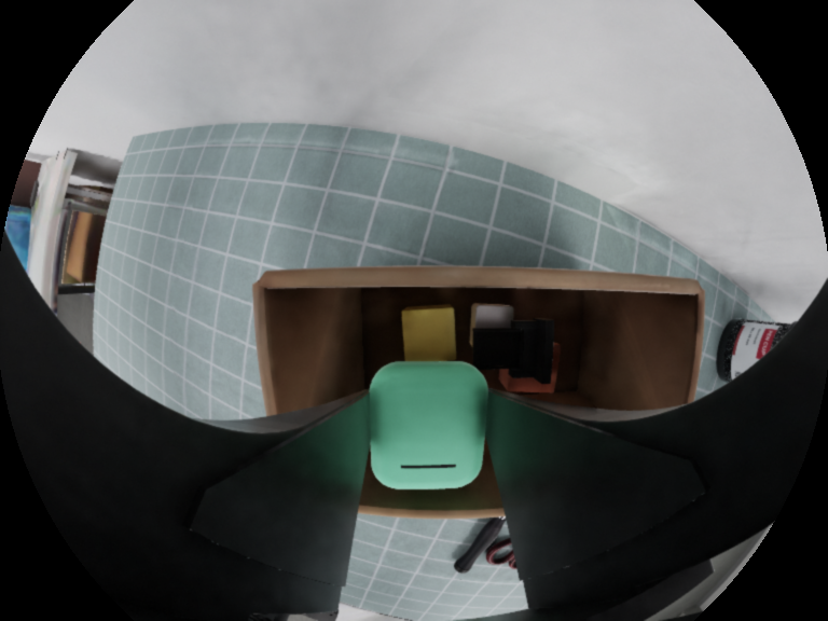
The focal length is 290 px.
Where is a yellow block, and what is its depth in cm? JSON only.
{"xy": [429, 336], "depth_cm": 18.8}
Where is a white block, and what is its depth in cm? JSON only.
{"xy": [483, 315], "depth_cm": 18.5}
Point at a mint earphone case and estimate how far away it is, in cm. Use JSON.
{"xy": [429, 417], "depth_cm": 9.4}
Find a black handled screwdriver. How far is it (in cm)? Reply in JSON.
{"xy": [464, 564], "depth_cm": 22.2}
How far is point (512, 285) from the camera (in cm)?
9.0
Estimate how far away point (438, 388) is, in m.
0.094
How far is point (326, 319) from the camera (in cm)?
15.5
